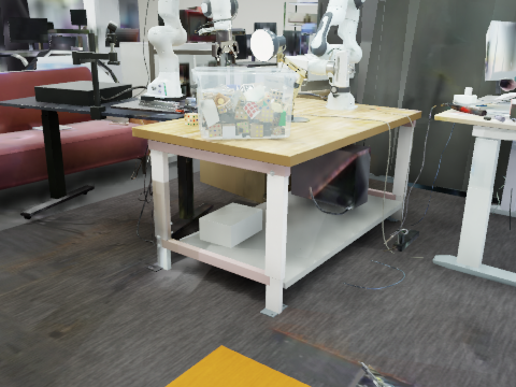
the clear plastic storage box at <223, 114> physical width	0.41 m
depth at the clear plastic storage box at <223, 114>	2.17 m
